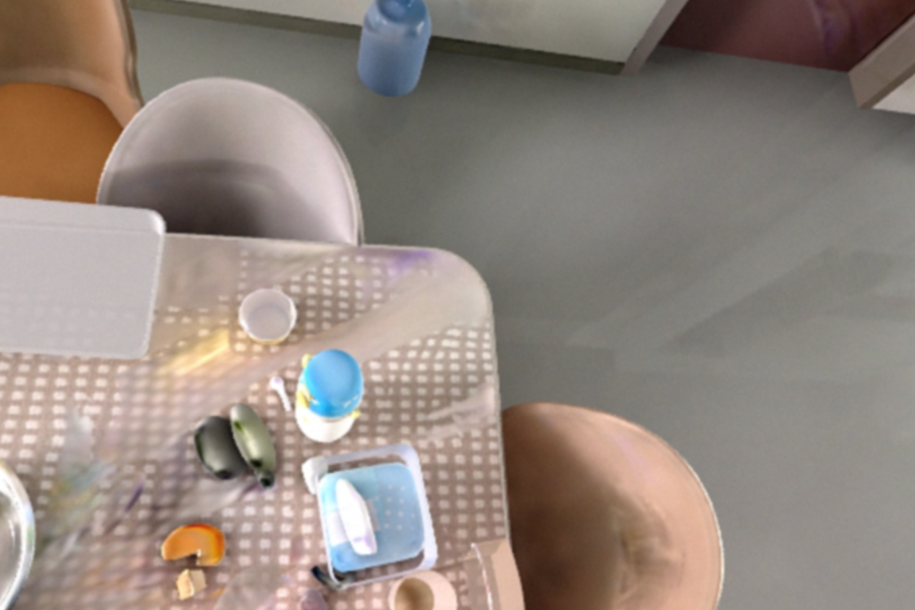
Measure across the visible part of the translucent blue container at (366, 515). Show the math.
Real size ≈ 13.5 cm
Edges: (321, 525), (427, 504)
Size in pixels = √((427 − 321)² + (525 − 504)²) = 108 px
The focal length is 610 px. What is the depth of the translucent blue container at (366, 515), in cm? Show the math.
Distance = focal length × real size / size in pixels = 610 × 13.5 / 108 = 76.2 cm
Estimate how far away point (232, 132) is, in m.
0.939
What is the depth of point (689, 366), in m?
1.819
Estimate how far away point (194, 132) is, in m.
0.928
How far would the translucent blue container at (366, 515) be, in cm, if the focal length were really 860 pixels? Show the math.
Distance = focal length × real size / size in pixels = 860 × 13.5 / 108 = 107.5 cm
